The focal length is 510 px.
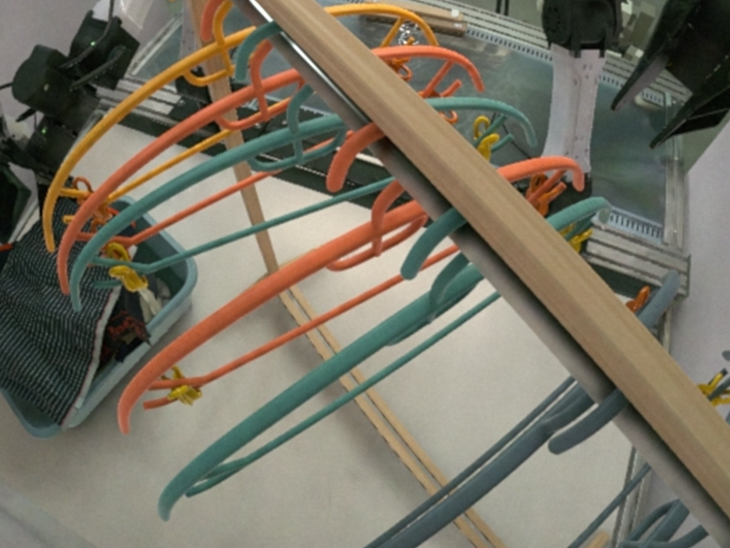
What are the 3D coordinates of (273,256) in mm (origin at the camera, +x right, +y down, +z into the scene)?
(-124, -23, 683)

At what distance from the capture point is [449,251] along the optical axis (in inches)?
13.58

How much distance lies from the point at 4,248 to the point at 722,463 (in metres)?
0.805

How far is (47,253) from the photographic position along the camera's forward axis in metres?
0.585

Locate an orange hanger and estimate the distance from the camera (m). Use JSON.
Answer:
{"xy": [245, 302], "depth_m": 0.248}

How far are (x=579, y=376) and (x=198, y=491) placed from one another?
8.89 inches

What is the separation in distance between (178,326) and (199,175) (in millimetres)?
528

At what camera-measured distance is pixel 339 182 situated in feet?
0.652

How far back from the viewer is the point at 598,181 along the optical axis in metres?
0.873

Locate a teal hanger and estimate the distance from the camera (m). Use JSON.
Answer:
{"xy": [466, 276], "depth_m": 0.245}

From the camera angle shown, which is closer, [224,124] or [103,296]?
[224,124]

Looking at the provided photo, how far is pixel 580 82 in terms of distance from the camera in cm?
59.0

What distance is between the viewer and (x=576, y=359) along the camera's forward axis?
6.14 inches

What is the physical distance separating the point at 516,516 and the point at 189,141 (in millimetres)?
832

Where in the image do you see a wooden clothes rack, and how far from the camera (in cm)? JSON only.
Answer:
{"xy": [453, 164], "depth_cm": 15.7}

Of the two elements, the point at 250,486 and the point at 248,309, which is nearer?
the point at 248,309

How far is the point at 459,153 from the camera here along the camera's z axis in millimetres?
158

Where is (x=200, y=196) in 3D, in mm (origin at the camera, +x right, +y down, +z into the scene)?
(-284, -129, 845)

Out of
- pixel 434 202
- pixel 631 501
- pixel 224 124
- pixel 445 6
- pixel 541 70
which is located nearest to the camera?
pixel 434 202

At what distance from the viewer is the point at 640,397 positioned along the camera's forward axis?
0.132m
